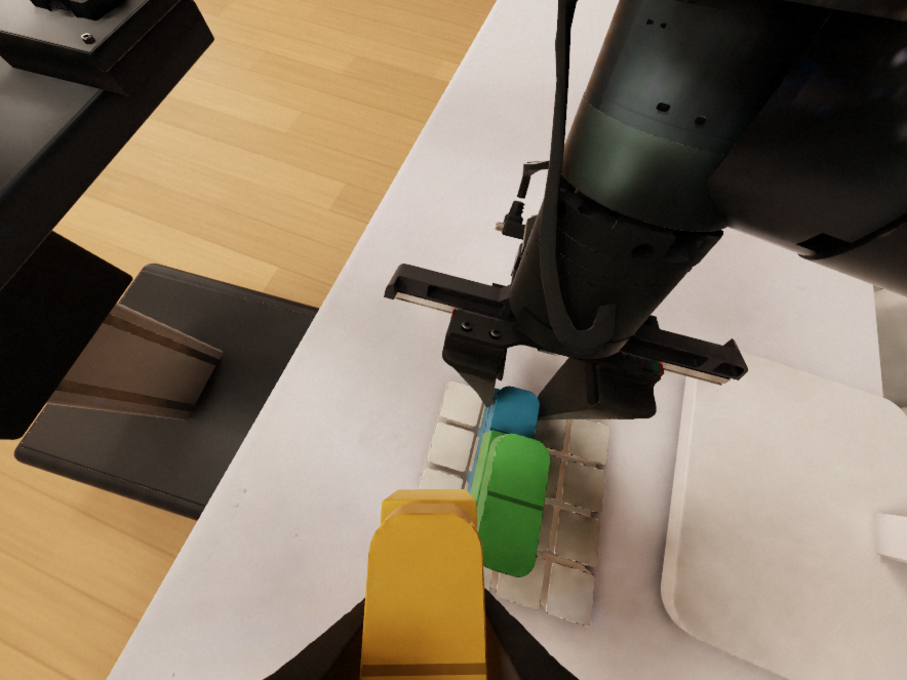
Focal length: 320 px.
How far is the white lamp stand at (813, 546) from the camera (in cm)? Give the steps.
Actual size: about 21.7 cm
Edge pixels: (772, 672), (865, 391)
Apparent size = sqrt((865 - 772)^2 + (672 - 391)^2) = 296 px
Depth = focal length * actual size / apparent size = 320 * 21.7 / 296 = 23.5 cm
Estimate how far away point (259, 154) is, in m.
1.331
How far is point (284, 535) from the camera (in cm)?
22.9
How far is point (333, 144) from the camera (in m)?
1.361
